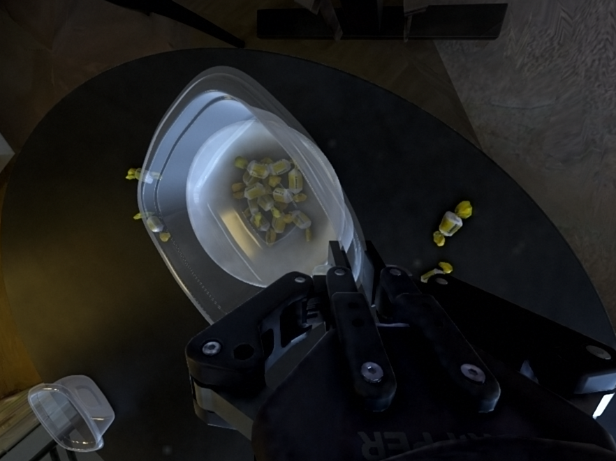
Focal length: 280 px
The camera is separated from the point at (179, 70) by 12.4 in.
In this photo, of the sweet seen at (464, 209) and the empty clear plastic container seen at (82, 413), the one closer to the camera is the sweet.
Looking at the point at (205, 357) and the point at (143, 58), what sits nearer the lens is the point at (205, 357).
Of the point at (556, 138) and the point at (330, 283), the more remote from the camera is the point at (556, 138).
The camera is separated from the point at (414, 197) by 11.6 in.
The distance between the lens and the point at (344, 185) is 12.2 in.
